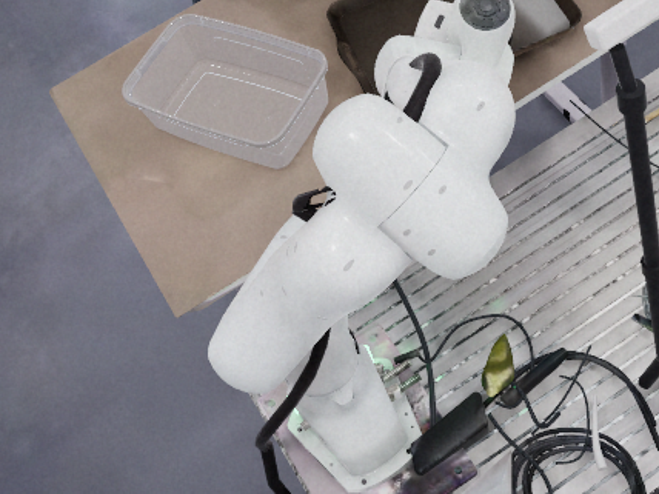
Query: Measured side to side, is the clear plastic box at 236,105 larger than 0.3 ft? True or false?
Result: true
Query: What size is the clear plastic box at 236,105 along its longest edge in feet? Roughly is fine.
Result: roughly 1 ft
